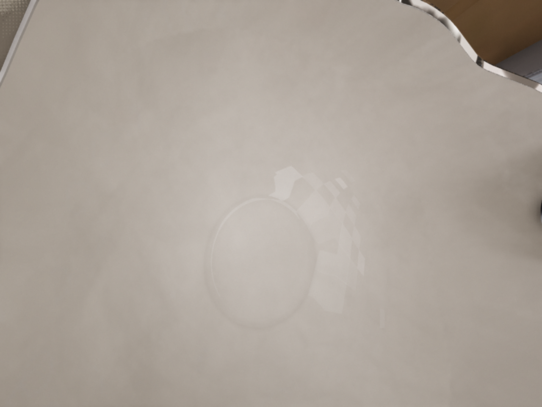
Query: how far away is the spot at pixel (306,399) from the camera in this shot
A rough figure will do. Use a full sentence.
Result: The camera is separated from the spot at pixel (306,399) by 7 cm.
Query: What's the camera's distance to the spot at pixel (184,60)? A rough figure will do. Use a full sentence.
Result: Along the camera's viewing axis, the spot at pixel (184,60) is 4 cm out.
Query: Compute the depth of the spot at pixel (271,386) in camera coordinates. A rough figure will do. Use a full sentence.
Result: From the viewpoint of this photo, the spot at pixel (271,386) is 7 cm away.
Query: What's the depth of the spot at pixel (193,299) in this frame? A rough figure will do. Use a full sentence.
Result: In this image, the depth of the spot at pixel (193,299) is roughly 6 cm.
